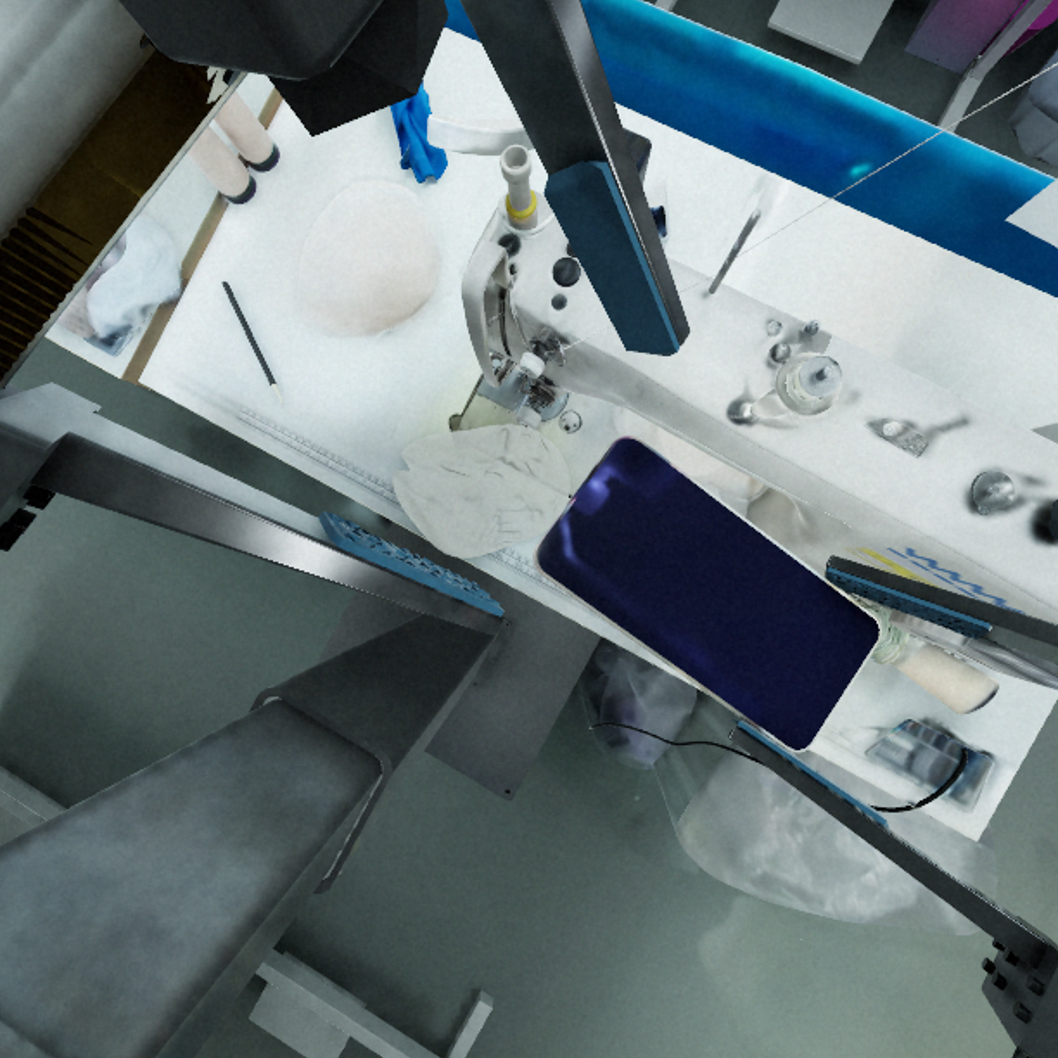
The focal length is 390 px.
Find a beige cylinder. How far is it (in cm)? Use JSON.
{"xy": [937, 671], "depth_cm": 32.4}
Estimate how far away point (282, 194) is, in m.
0.472
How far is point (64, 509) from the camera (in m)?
1.312
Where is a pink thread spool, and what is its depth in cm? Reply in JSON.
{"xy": [210, 158], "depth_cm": 42.3}
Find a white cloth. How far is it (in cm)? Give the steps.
Pixel: (158, 265)
Edges: (90, 322), (170, 238)
Apparent size = √((170 - 90)² + (322 - 238)²) = 116 px
Actual size ≈ 13.9 cm
Depth = focal length · actual size / apparent size = 390 · 13.9 / 116 = 46.7 cm
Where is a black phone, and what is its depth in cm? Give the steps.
Pixel: (758, 633)
Edges: (573, 494), (846, 692)
Apparent size = √((846 - 573)² + (692 - 494)²) = 337 px
Actual size ≈ 15.8 cm
Depth = focal length · actual size / apparent size = 390 · 15.8 / 337 = 18.3 cm
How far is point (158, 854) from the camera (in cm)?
20.5
